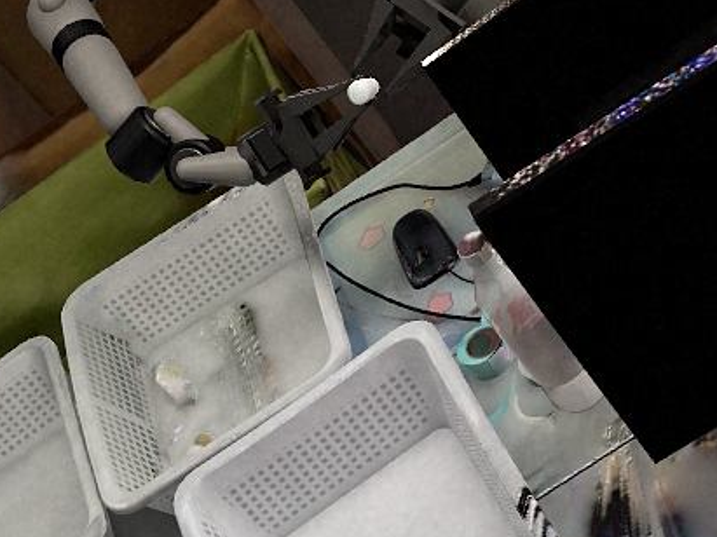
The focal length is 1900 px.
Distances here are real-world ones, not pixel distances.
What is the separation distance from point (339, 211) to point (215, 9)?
0.536m

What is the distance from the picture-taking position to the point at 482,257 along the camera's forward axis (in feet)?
5.558

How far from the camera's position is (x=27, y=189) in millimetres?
2708

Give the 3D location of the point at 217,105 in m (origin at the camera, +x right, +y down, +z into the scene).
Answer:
(-0.197, -0.227, 2.648)

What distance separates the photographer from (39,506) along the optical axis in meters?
2.174

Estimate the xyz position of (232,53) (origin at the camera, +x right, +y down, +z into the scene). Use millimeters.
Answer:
(-173, -297, 2617)

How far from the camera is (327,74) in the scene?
9.986ft

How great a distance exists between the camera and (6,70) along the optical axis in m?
3.337

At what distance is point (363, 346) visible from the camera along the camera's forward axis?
2054 millimetres

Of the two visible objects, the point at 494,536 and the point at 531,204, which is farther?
the point at 494,536

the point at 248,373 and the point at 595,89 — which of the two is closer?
the point at 595,89

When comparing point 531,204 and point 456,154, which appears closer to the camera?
point 531,204

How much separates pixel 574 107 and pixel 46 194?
1.156 m

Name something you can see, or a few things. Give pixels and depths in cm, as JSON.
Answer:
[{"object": "black mouse", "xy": [414, 248], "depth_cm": 207.0}]

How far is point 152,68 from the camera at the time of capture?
266.1 cm

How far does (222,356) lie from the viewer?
2.172m

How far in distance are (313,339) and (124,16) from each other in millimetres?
1401

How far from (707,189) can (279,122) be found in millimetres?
597
